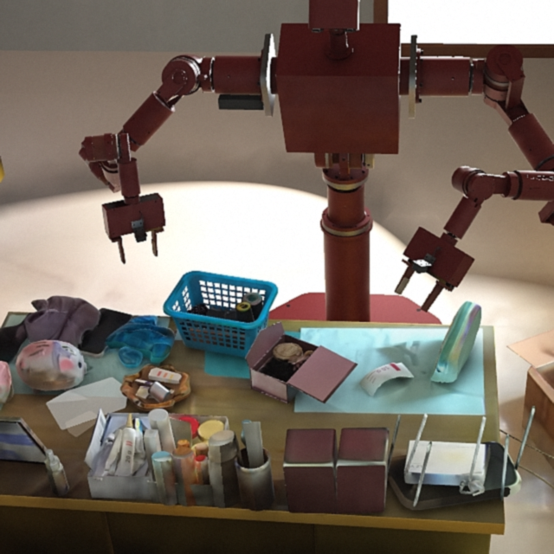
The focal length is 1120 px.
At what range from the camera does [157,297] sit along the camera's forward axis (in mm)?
4041

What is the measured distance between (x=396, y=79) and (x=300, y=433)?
34.59 inches

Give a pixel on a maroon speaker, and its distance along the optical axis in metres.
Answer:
(353,462), 2.137 metres

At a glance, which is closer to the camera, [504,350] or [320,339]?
[320,339]

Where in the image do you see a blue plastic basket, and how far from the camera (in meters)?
(251, 336), 2.563 meters

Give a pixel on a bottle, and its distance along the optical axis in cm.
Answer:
[180, 463], 220.5 cm

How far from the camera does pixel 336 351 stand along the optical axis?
262.6cm

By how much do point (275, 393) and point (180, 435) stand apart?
28.2 centimetres

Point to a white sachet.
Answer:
(381,374)

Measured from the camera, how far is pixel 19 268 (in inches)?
166.24

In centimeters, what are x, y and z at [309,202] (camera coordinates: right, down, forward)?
(13.0, -29.6, 448.6)

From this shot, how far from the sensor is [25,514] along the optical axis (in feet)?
7.77

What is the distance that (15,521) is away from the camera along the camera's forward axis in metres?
2.39

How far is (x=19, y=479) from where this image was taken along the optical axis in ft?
7.71

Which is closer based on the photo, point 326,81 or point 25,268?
point 326,81

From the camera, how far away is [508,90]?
2609mm

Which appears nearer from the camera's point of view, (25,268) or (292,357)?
(292,357)

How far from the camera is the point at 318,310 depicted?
11.630 feet

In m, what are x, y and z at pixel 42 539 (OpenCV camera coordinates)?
(-0.503, 0.564, 2.412)

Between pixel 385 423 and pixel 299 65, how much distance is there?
852mm

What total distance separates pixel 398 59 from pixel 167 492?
1.12 meters

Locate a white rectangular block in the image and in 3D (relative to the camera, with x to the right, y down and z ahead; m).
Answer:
[170,378], at (-0.240, 0.230, 2.545)
